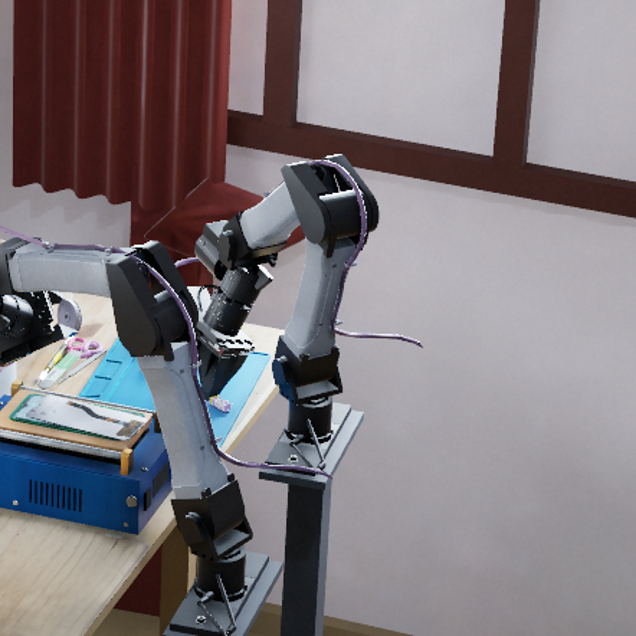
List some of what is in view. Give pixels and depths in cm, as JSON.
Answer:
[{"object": "blue screen separator machine", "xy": [97, 482], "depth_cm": 400.9}, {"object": "display panel", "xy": [58, 413], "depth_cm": 408.2}]

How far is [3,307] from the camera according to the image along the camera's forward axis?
12.877 feet

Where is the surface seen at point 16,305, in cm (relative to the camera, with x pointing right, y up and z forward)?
(-40.1, 1.6, 396.9)

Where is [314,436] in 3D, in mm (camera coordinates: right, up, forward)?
(-5, -168, 4216)

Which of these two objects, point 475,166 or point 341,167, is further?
point 475,166

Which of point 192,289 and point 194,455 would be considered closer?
point 194,455

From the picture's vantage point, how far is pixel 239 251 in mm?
4283

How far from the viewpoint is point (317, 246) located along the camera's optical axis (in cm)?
409.7

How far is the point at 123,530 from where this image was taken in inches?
158.58

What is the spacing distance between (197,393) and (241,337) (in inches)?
23.09

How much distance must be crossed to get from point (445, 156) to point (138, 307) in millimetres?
1248

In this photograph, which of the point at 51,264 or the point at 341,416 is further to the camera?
the point at 341,416

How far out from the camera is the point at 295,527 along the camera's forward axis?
4.320m

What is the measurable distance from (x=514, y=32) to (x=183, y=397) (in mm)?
1221

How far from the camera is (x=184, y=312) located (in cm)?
377.3

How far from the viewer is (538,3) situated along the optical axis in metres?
4.742

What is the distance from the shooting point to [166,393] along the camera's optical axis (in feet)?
12.417

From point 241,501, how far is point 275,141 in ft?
4.085
